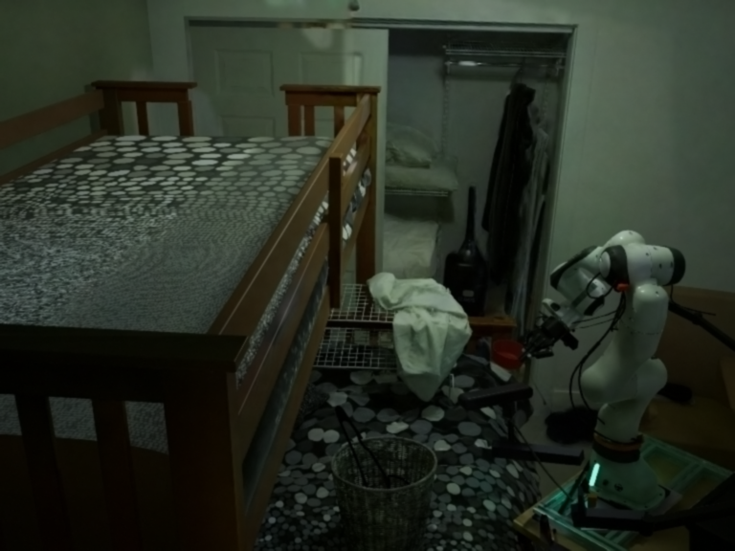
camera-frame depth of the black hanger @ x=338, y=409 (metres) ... 2.0
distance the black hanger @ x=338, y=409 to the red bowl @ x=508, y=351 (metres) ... 0.8
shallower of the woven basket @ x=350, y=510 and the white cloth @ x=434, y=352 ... woven basket
